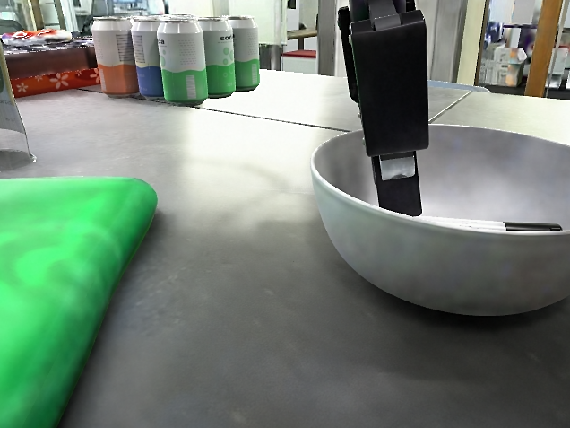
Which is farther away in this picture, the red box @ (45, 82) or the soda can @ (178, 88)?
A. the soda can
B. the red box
B. the red box
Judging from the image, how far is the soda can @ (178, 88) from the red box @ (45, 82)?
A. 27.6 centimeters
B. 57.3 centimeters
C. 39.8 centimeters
A. 27.6 centimeters
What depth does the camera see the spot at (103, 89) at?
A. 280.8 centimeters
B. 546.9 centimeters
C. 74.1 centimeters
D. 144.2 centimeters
C. 74.1 centimeters
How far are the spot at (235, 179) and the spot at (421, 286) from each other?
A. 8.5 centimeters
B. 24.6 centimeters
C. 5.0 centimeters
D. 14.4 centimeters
B. 24.6 centimeters
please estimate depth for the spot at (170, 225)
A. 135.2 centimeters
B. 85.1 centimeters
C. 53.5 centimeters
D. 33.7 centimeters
D. 33.7 centimeters
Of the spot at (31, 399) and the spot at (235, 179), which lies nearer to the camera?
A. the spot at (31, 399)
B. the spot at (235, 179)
A. the spot at (31, 399)
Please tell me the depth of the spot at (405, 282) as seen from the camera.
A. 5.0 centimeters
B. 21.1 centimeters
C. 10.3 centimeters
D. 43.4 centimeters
B. 21.1 centimeters
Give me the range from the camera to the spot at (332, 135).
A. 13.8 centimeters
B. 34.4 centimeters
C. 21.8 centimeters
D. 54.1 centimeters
D. 54.1 centimeters
